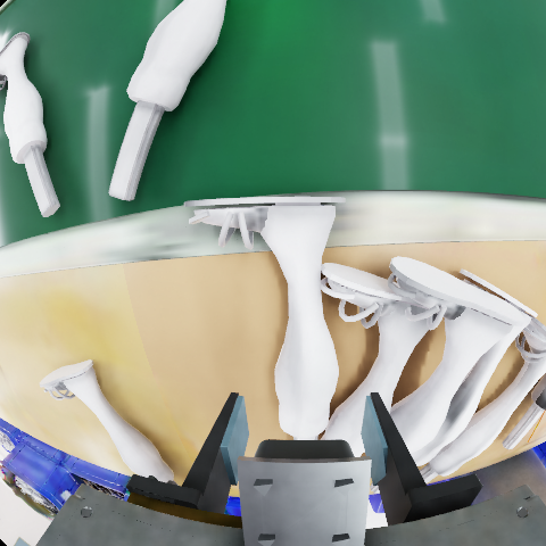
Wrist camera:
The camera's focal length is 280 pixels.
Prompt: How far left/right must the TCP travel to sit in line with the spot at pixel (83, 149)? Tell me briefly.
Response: 180 millimetres left, roughly.

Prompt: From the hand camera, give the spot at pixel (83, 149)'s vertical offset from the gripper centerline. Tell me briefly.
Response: 168 millimetres up in the wrist view.

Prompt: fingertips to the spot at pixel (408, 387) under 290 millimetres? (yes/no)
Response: yes

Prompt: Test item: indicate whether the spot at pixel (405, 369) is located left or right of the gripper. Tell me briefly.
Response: Pretty sure it's right.

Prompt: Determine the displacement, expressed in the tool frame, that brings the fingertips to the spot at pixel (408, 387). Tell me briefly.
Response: Shift 88 millimetres right, 34 millimetres down and 71 millimetres forward.

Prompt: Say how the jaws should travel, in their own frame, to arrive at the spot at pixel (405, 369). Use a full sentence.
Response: Move the gripper 81 millimetres right, 14 millimetres down and 69 millimetres forward.

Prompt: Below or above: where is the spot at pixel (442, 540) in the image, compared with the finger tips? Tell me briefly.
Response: The spot at pixel (442, 540) appears below the finger tips in the image.

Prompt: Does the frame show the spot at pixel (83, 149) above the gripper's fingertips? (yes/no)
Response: Yes.

